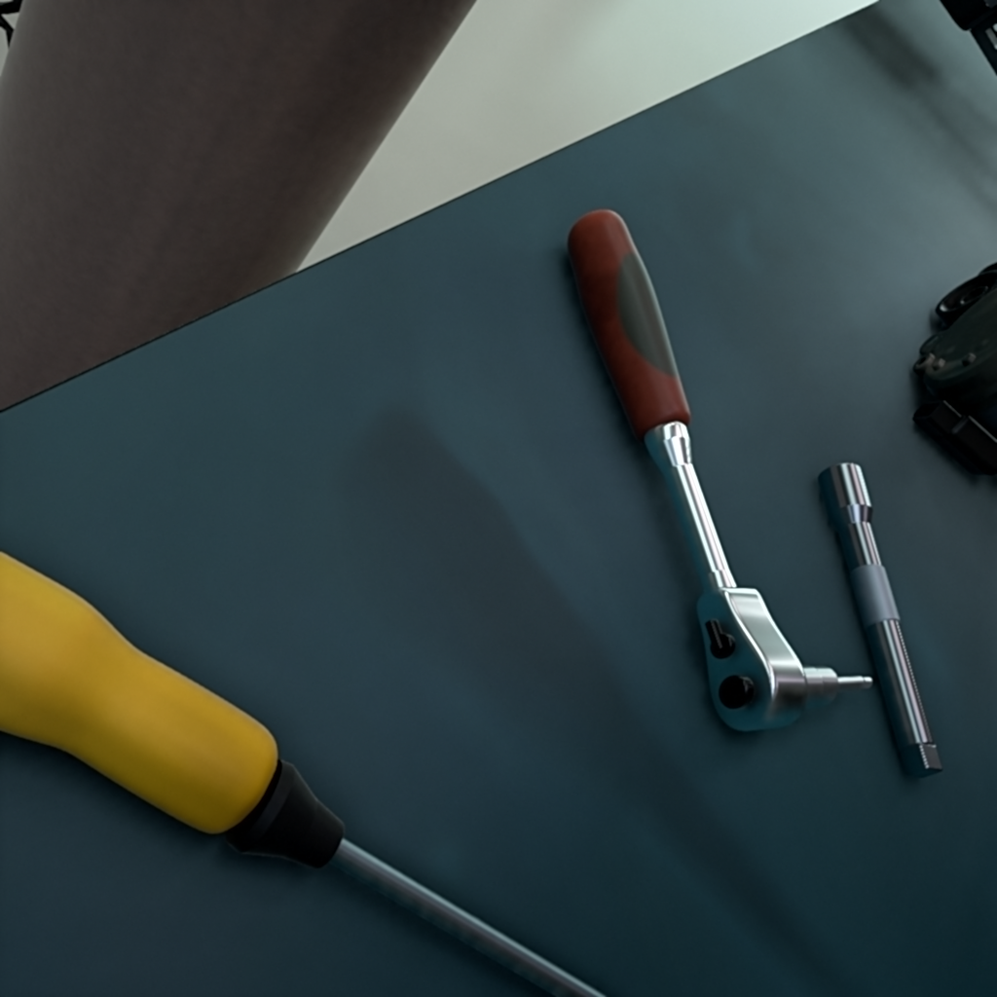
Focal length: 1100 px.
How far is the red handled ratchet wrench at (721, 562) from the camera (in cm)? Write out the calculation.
Physical size ≈ 16.9 cm
Endpoints: (579, 298), (802, 711)
Size in the image = √((802 − 579)² + (711 − 298)²) = 469 px
Depth = focal length × physical size ÷ size in the image = 1100 × 16.9 ÷ 469 = 39.6 cm
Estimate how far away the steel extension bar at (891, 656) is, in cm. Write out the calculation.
Physical size ≈ 12.6 cm
Endpoints: (836, 464), (925, 776)
Size in the image = √((925 − 836)² + (776 − 464)²) = 324 px
Depth = focal length × physical size ÷ size in the image = 1100 × 12.6 ÷ 324 = 42.8 cm
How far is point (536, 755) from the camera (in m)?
0.305
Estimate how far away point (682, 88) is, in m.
2.361
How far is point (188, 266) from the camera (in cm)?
48.1
